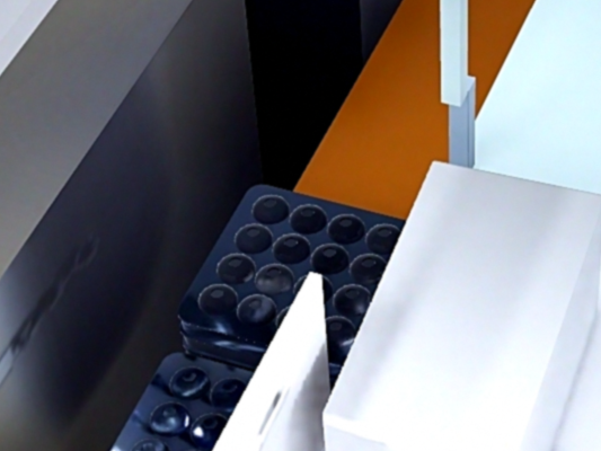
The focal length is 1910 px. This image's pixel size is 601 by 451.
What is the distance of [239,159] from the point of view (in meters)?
3.651

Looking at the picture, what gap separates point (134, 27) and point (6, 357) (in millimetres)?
636

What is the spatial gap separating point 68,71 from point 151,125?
17.4cm

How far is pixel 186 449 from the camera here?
2700 mm

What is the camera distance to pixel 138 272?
331.3cm

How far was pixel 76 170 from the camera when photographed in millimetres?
2979

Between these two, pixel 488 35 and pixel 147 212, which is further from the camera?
pixel 488 35

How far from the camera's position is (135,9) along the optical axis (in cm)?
323.8

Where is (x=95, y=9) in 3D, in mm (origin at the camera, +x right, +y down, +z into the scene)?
(-349, -367, 3245)

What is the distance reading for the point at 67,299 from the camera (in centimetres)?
306.3

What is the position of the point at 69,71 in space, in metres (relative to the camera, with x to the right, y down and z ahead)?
(-0.380, -0.253, 3.138)

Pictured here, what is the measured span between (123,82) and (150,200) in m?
0.260

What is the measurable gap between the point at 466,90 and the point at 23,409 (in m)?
0.945

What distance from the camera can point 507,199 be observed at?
231.6 cm

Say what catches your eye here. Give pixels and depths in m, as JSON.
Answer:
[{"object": "white box", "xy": [488, 297], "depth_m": 2.208}]

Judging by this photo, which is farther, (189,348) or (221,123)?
(221,123)

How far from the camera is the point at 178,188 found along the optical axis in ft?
11.141

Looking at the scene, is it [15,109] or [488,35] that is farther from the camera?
[488,35]
